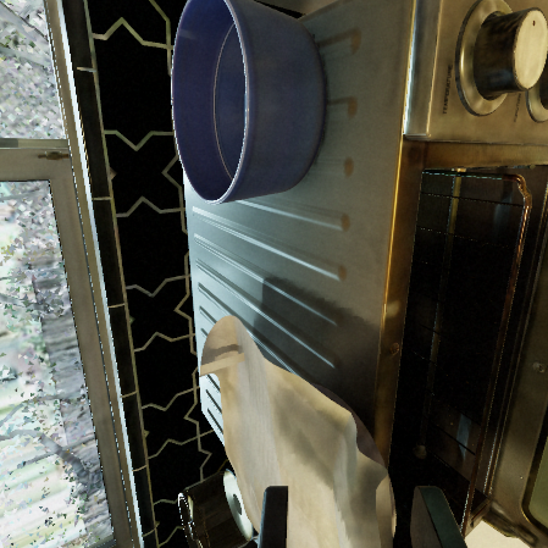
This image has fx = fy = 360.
**Question:** From the camera's point of view, how much farther is the white cloth near column 252, row 388 than point column 378, row 78?
Options: 13.7 in | 7.1 in | 3.7 in | 1.9 in
**Answer:** 1.9 in

**Question:** Straight-line distance, the blue bowl near column 264, row 134 to the white cloth near column 252, row 388?
Options: 8.8 in | 3.1 in | 5.2 in | 14.7 in
**Answer:** 5.2 in

**Question:** What's the depth of the blue bowl near column 264, row 134 in this frame?
Options: 1.8 in | 3.4 in | 12.2 in | 6.4 in
**Answer:** 6.4 in

**Question:** What's nearer the camera in this picture, point column 158, row 437 or point column 328, row 476?
Options: point column 158, row 437 | point column 328, row 476
**Answer:** point column 328, row 476

